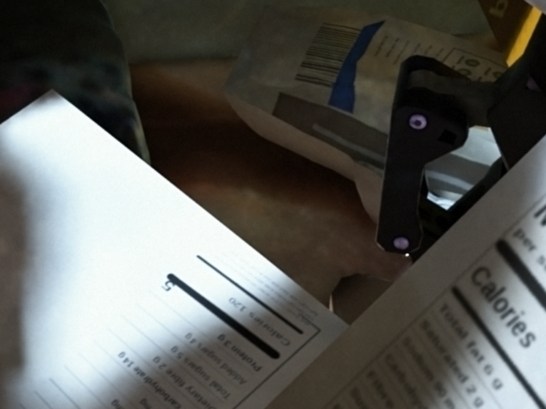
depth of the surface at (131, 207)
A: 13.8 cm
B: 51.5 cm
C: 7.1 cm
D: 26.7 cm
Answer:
B
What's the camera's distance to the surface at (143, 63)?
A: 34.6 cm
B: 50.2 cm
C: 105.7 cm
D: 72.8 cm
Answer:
D
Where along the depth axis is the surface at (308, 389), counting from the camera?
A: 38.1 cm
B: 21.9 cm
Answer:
A
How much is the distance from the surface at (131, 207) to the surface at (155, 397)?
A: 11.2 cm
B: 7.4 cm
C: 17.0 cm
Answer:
B
